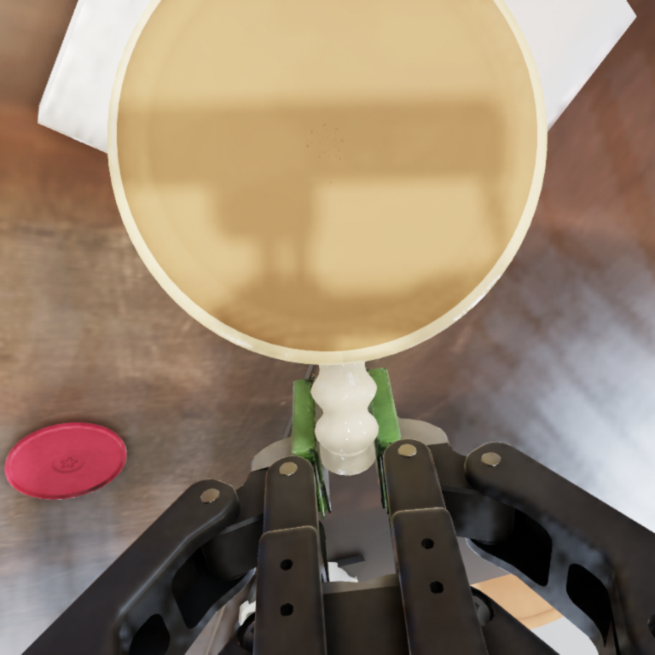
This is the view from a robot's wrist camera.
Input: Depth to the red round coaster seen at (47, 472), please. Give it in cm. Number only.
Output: 42.9
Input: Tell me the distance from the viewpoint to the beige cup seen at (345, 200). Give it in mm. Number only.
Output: 104
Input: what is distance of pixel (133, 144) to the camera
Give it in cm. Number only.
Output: 10.2
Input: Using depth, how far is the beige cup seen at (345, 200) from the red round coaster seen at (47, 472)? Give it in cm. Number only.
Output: 42.8
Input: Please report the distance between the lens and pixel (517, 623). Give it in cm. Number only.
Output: 9.0
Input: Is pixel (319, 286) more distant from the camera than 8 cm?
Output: Yes
